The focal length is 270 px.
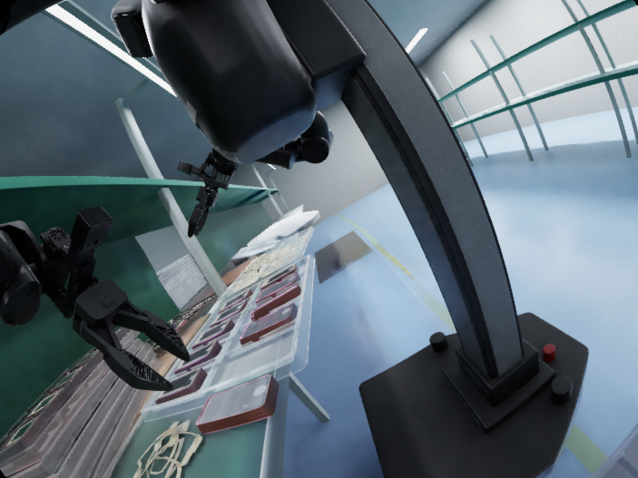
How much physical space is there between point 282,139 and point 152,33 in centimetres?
27.9

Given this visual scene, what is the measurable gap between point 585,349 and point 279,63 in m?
0.86

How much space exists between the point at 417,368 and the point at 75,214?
1.09 meters

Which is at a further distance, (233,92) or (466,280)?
(466,280)

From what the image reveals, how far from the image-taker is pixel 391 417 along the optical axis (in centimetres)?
61.9

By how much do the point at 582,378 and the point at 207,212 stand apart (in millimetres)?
1152

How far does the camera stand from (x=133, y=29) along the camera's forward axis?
0.32 metres

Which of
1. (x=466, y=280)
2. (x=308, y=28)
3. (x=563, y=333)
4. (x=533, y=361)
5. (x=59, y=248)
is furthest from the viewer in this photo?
(x=563, y=333)

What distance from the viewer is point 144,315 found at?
33.0 cm

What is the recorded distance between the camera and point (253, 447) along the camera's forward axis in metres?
0.19

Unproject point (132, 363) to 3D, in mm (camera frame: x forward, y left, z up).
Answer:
(254, 229, -150)

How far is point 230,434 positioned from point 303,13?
0.54 metres

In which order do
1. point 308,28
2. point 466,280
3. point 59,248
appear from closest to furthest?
point 59,248, point 308,28, point 466,280

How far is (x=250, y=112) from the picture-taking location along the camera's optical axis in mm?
303

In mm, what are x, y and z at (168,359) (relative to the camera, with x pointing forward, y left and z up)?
(533, 360, -284)

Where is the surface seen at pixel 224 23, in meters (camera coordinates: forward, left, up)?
(0.247, 0.117, 0.266)

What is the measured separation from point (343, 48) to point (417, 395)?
81.7cm

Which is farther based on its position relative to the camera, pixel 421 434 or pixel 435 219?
pixel 421 434

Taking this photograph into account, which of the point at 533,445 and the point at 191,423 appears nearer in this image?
the point at 191,423

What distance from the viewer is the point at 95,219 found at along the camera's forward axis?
0.795 feet

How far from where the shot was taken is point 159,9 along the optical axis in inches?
9.09

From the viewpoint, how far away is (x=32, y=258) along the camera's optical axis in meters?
0.22

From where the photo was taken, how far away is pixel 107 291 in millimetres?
291
